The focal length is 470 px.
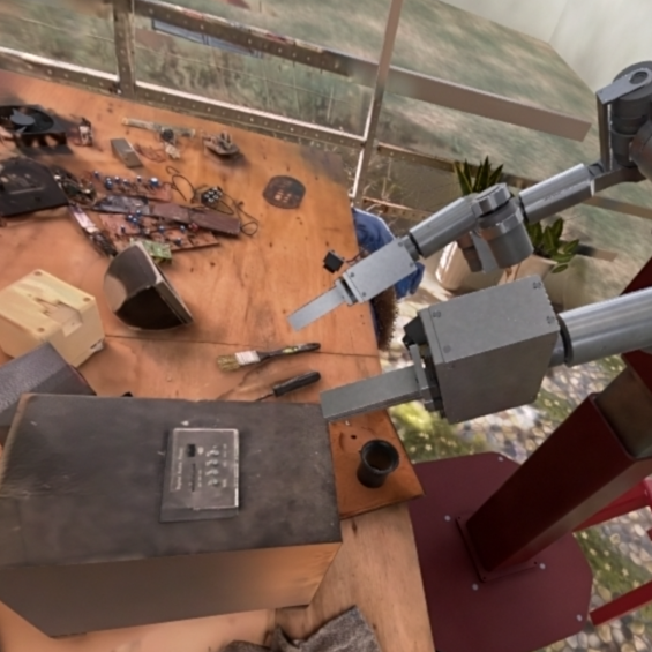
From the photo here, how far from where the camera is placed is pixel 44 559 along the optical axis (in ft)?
1.112

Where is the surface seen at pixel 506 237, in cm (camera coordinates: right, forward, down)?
(24.1, 61.9, -11.3)

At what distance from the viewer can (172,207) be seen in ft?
3.525

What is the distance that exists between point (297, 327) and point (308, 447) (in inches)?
9.25

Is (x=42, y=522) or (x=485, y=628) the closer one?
(x=42, y=522)

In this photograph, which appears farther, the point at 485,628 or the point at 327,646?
the point at 485,628

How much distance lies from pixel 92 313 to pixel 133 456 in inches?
15.57

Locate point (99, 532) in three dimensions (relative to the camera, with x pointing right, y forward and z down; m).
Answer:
(-0.165, 0.357, 0.157)

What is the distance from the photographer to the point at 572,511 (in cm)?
74.6

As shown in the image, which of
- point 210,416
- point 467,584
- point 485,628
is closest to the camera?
point 210,416

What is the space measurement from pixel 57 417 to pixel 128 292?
0.371 metres

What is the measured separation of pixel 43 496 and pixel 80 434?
0.058 meters

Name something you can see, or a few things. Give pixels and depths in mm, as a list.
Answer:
- cream box (66, 309): 714 mm
- open speaker cabinet (202, 538): 362 mm

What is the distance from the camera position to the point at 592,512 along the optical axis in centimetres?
79.9

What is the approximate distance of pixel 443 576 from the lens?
959 mm

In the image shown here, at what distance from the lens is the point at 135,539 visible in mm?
356

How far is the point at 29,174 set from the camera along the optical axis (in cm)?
102.9

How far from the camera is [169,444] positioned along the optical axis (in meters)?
0.417
